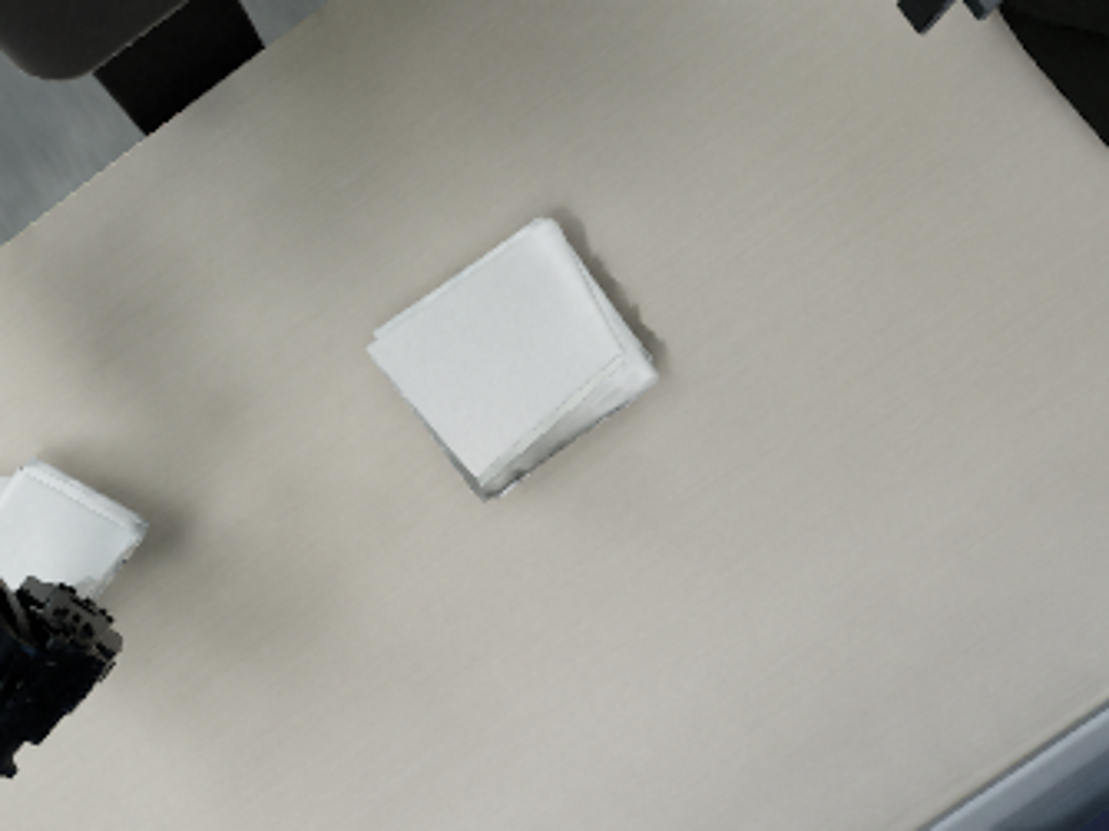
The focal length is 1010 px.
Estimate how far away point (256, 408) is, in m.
0.895
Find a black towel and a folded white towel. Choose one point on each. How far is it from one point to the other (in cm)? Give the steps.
Black towel: at (1097, 71), depth ≈ 82.0 cm
Folded white towel: at (521, 395), depth ≈ 80.4 cm
Offset across the image ≈ 54.0 cm
Depth offset = 82.0 - 80.4 = 1.6 cm
Straight-line distance = √(offset across the image² + depth offset²) = √(54.0² + 1.6²) = 54.0 cm
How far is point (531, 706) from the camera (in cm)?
82.4
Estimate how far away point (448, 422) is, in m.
0.806
